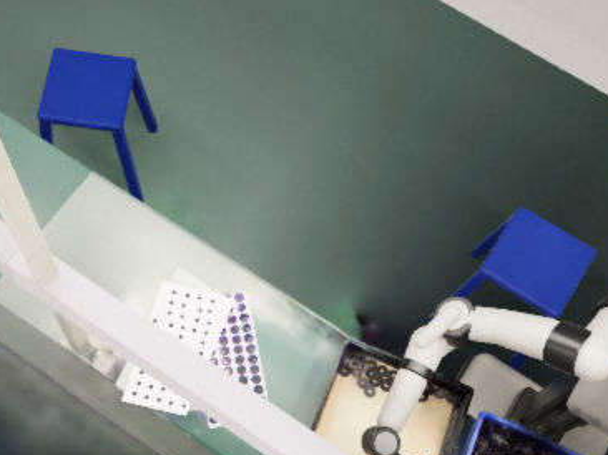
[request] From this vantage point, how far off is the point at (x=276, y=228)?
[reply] Maybe 2.90 metres.
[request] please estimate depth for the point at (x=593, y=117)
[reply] 3.23 metres or so.
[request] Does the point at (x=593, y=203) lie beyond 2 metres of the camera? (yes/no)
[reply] yes
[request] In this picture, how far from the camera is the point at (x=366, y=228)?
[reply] That's 2.93 metres.
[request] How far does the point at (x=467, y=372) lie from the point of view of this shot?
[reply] That's 2.56 metres.
